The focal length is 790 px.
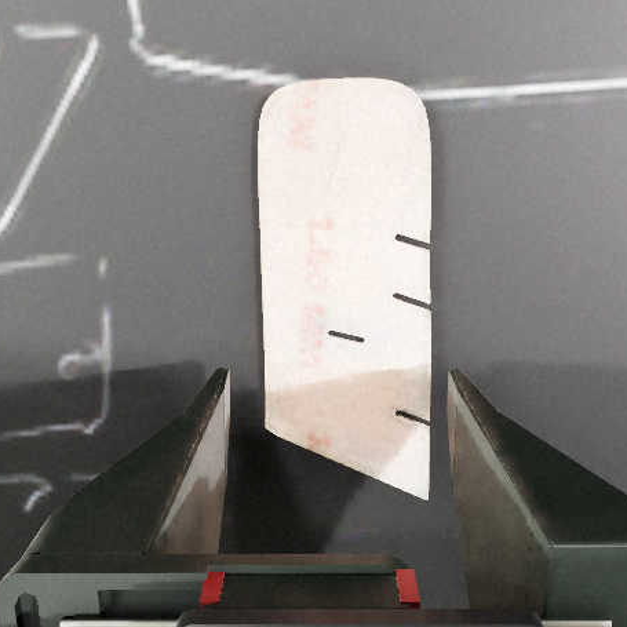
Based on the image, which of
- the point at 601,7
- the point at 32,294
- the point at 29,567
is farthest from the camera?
the point at 32,294

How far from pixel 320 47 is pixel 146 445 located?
9.7 cm

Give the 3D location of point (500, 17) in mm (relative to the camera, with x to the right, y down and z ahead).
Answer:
(42, -66, 179)

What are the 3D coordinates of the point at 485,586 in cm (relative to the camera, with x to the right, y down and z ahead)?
(3.5, 5.5, 15.9)

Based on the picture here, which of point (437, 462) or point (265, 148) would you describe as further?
point (437, 462)

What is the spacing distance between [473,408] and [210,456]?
0.188 feet

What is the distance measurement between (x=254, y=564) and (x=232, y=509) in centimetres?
10.3

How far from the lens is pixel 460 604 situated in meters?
0.225

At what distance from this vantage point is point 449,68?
0.599 ft

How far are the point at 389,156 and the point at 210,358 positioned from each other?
0.068 metres

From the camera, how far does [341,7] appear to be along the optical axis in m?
0.179

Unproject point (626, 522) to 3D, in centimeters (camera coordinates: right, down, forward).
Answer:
(5.0, 3.3, 12.6)

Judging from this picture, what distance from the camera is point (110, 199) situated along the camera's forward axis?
19.3cm

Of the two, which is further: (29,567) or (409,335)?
(409,335)

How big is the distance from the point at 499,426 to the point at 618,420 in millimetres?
63

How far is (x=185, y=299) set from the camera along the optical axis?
20.0 centimetres

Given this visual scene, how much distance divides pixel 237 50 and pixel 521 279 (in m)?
0.087

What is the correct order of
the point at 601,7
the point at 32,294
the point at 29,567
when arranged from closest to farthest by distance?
the point at 29,567, the point at 601,7, the point at 32,294

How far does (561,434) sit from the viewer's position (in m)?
0.209

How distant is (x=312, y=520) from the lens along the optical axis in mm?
218

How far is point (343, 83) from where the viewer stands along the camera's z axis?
182mm

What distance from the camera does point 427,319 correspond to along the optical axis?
19.8 centimetres

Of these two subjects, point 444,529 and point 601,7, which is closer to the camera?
point 601,7
